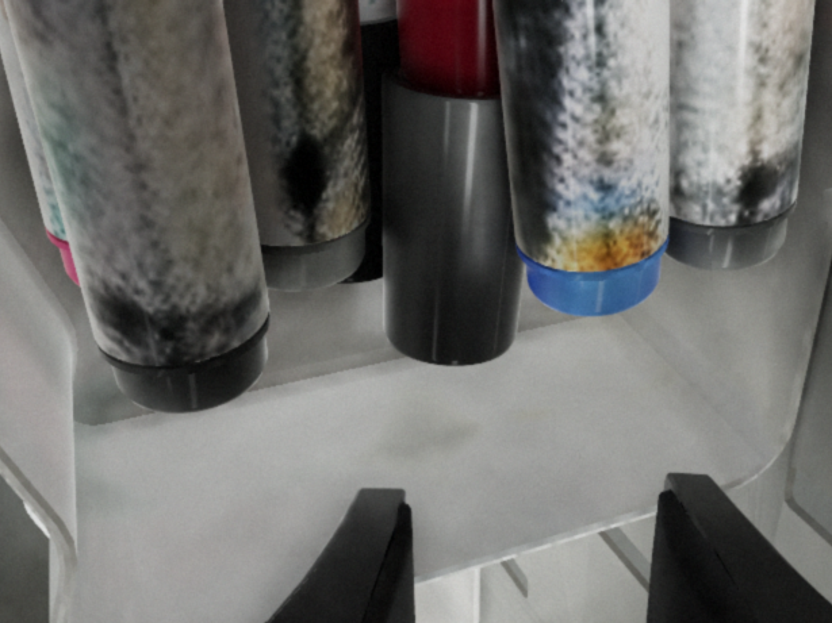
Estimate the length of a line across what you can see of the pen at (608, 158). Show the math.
Actual span ≈ 1.4 cm
Edge pixels: (507, 158), (669, 158)
Span in pixels = 669 - 507 = 162 px
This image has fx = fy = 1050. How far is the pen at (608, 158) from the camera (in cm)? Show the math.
Depth = focal length * actual span / span in pixels = 1050 * 1.4 / 162 = 9.1 cm
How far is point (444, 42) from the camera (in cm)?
9.7
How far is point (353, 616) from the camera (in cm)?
7.9
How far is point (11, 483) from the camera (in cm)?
8.9
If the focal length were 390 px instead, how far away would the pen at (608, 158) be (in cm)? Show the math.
Depth = focal length * actual span / span in pixels = 390 * 1.4 / 162 = 3.4 cm
